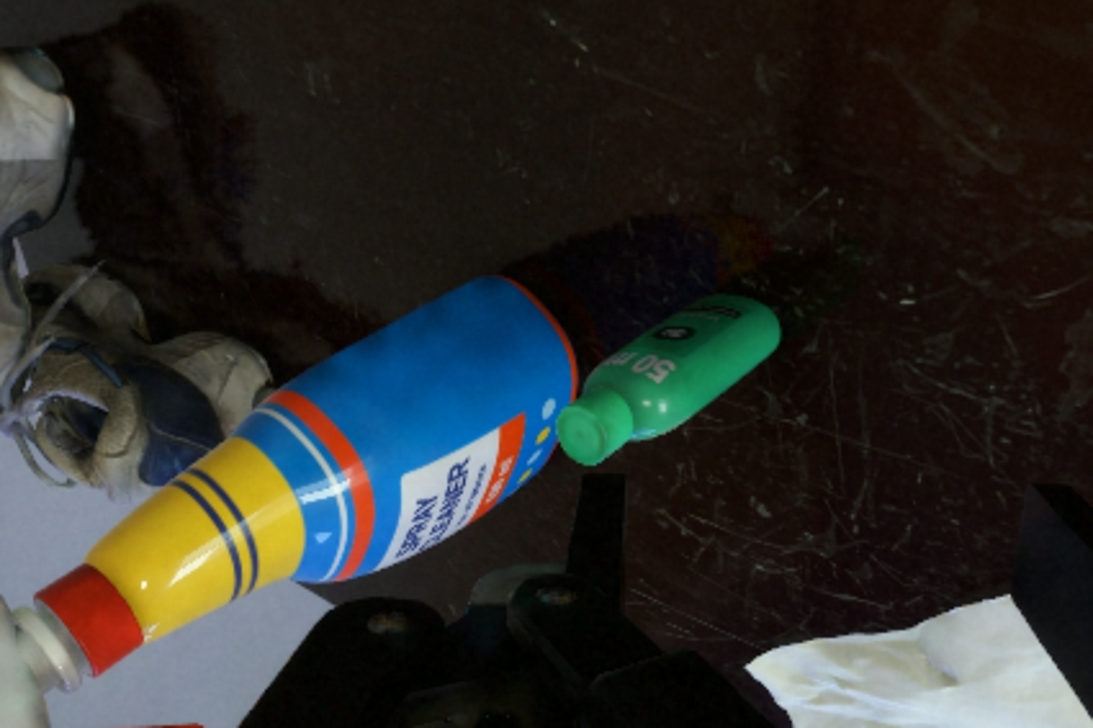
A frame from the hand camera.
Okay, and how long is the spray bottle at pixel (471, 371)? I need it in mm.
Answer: 193mm
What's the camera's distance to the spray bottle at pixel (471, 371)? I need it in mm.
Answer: 400mm
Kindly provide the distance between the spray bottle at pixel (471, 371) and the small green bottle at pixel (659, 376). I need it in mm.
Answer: 100mm
